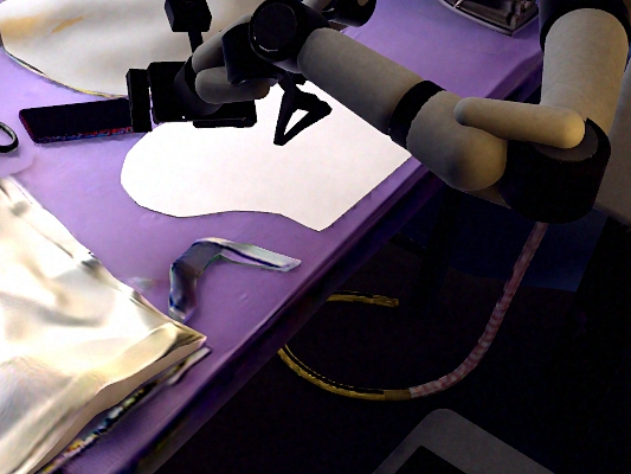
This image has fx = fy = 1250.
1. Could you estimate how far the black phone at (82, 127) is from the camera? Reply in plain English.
Maybe 1.67 metres.
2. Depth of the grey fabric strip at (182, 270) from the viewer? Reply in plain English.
I'd estimate 1.48 metres.
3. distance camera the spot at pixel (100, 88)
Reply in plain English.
Roughly 1.76 metres from the viewpoint.
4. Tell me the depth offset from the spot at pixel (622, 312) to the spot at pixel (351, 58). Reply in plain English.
My estimate is -1.22 metres.
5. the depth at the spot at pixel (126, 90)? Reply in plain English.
Roughly 1.77 metres.
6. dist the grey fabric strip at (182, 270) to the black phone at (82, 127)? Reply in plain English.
They're about 0.31 metres apart.
